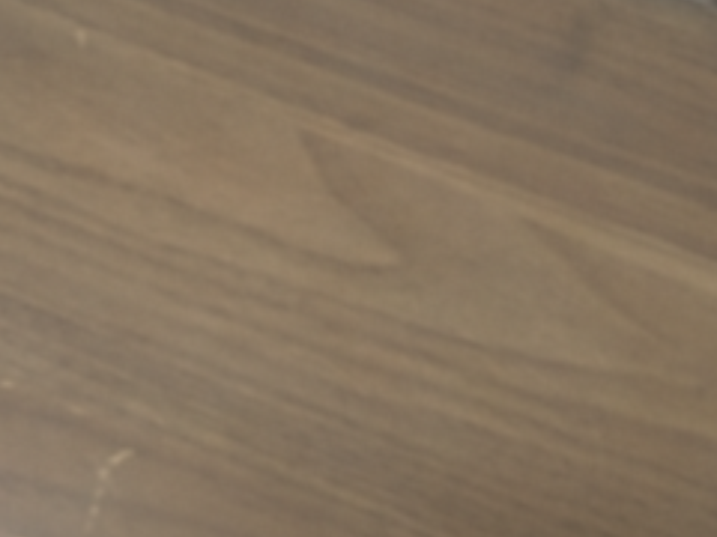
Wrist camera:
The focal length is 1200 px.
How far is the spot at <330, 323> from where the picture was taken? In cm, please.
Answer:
I'd say 26.6 centimetres.
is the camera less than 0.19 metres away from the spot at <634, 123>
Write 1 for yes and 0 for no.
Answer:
0
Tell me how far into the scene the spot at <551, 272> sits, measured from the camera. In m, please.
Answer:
It's about 0.274 metres away.
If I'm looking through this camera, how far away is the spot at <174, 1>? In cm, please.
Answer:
The camera is 29.4 centimetres from the spot at <174, 1>.
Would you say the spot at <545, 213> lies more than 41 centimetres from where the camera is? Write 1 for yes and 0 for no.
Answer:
0
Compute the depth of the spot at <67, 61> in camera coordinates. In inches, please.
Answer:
Somewhere near 11.3 inches.
